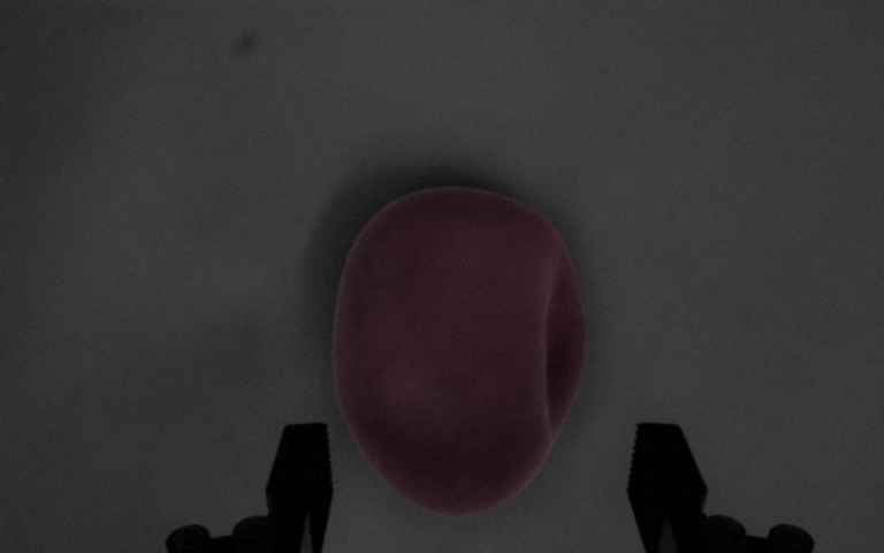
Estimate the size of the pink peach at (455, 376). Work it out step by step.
True span ≈ 7.0 cm
Opposite edges: (443, 514), (473, 189)
Span in the image = √((473 − 443)² + (514 − 189)²) = 326 px
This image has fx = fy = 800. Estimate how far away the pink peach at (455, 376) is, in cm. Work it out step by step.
Distance from the camera = focal length × true span / span in the image = 800 × 7.0 / 326 = 17.2 cm
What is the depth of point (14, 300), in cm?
19.3
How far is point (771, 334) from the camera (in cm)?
21.4
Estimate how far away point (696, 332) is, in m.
0.212
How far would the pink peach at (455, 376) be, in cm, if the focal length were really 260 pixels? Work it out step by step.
Distance from the camera = focal length × true span / span in the image = 260 × 7.0 / 326 = 5.6 cm
